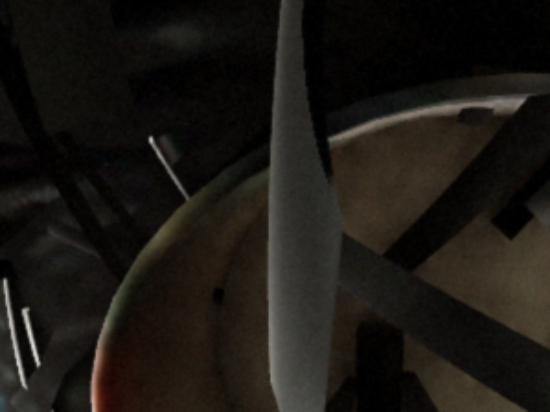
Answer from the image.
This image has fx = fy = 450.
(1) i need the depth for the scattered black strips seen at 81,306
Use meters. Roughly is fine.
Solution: Approximately 0.15 meters.
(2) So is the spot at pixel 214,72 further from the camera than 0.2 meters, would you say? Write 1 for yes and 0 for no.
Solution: 0
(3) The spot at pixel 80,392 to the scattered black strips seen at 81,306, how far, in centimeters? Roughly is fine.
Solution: I get 4 centimeters.
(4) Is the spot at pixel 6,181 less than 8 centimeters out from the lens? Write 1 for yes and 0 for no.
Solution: 0
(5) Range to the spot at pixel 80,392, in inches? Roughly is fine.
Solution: That's 6 inches.
